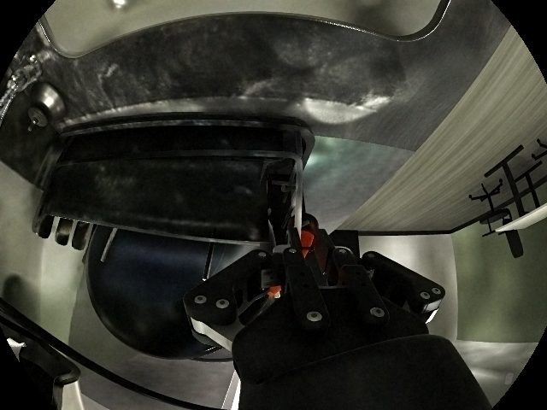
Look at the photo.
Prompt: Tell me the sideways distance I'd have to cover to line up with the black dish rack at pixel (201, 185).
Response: Left by 100 mm

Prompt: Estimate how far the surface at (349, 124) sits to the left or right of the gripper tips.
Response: Right by 67 mm

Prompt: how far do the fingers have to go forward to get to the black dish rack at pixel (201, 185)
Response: 44 mm

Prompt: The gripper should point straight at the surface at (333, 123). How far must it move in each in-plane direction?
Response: Right by 46 mm; up by 104 mm

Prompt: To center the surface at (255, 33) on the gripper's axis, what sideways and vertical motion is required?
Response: Left by 42 mm; up by 175 mm

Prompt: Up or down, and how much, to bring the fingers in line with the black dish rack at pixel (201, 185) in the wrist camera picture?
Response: Up by 36 mm

